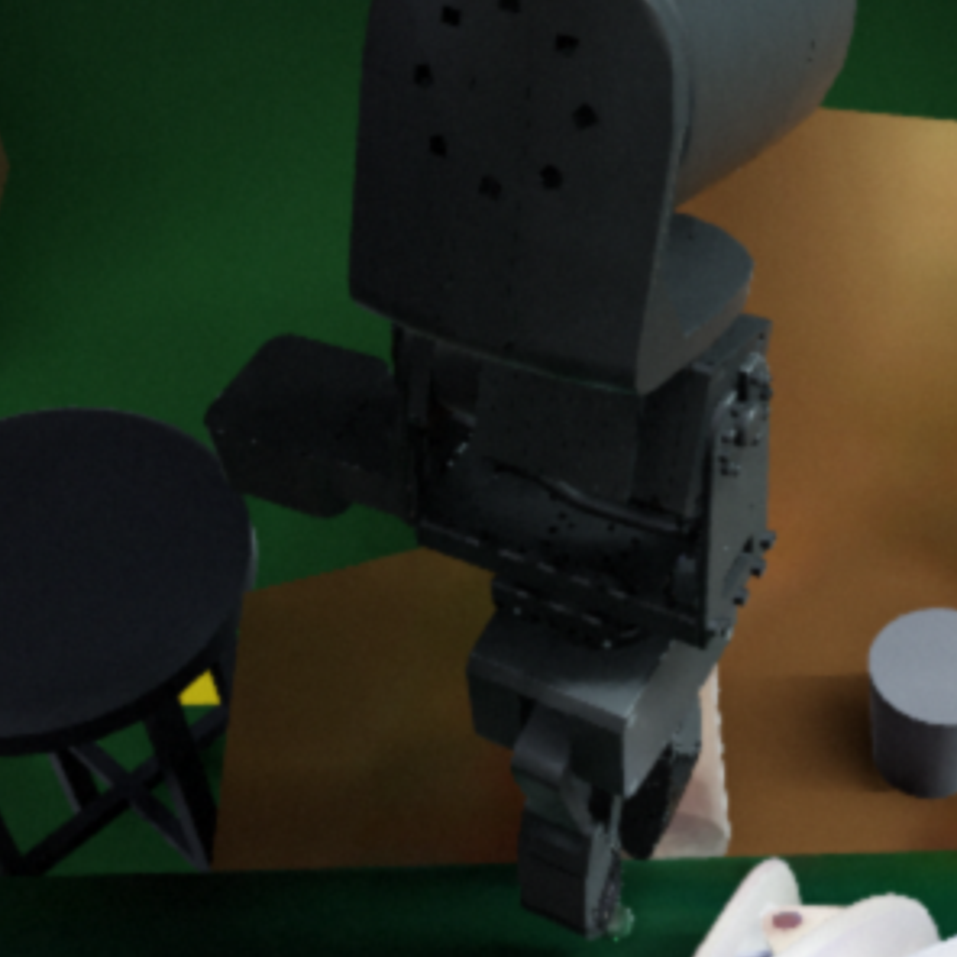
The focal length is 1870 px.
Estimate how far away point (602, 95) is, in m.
0.38
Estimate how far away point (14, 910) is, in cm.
75.5
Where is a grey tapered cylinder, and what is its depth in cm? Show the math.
Pixel: (948, 667)
Edges: (944, 607), (944, 798)
Apparent span = 798 - 607 = 191 px
Actual span: about 9.5 cm
Depth = focal length * actual span / apparent span = 1870 * 9.5 / 191 = 93.0 cm
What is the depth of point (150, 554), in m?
1.26
